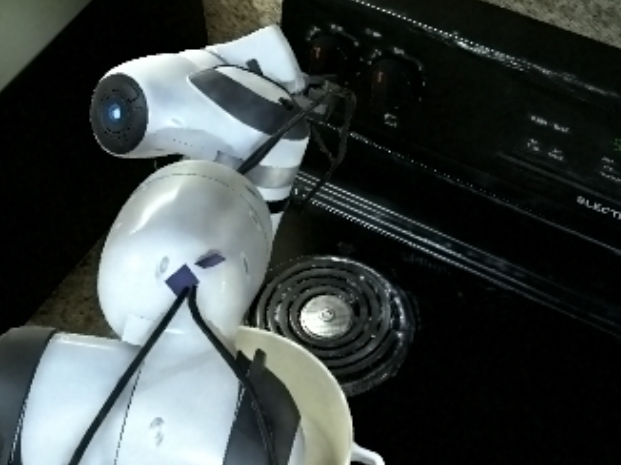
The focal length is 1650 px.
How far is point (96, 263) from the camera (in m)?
1.905
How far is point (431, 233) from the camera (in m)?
1.782
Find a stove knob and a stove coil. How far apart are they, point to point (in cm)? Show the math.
Stove knob: pixel (389, 80), depth: about 163.2 cm
Stove coil: pixel (332, 326), depth: about 171.5 cm
Gap across the image: about 26.1 cm
Depth gap = 171.5 - 163.2 = 8.3 cm
Total distance = sqrt(gap across the image^2 + depth gap^2) = sqrt(26.1^2 + 8.3^2) = 27.4 cm
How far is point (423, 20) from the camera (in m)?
1.619
